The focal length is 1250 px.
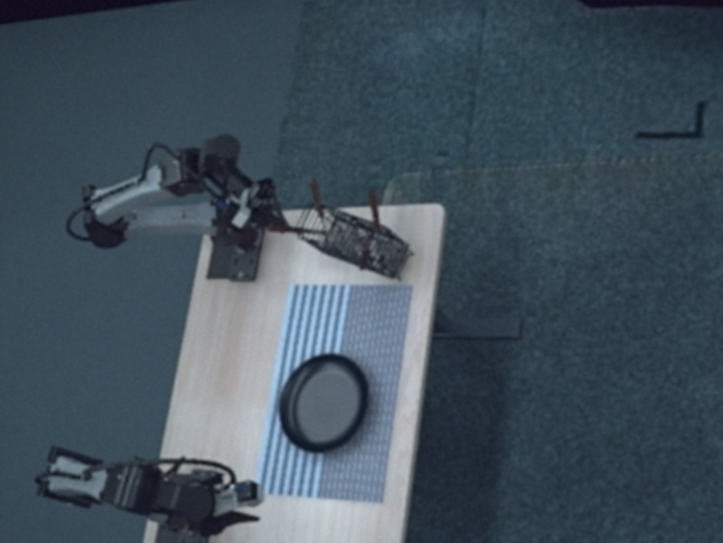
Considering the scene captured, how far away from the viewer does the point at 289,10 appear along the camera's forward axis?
12.766 feet

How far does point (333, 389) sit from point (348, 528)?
283 millimetres

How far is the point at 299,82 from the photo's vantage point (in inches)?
148.52

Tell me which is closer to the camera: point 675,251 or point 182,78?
point 675,251

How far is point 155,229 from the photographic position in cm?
263.9

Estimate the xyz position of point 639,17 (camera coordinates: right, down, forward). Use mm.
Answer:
(741, -677, 3319)

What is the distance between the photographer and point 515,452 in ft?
10.037

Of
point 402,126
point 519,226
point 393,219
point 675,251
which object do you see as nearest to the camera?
point 393,219

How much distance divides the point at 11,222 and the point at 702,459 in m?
2.393

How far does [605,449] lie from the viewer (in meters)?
2.961

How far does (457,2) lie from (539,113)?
1.575ft

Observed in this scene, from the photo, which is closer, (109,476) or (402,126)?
(109,476)

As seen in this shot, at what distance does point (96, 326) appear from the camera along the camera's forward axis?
3.802 m

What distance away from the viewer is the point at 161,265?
12.366ft

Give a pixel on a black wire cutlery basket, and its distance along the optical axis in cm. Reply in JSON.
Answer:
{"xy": [336, 254], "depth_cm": 258.4}

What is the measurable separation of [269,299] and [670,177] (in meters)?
1.096

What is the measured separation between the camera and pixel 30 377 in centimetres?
385.3

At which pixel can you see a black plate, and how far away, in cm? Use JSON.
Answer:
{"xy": [326, 399], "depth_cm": 255.2}

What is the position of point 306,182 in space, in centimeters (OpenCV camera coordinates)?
(-16.0, -25.9, 363.0)
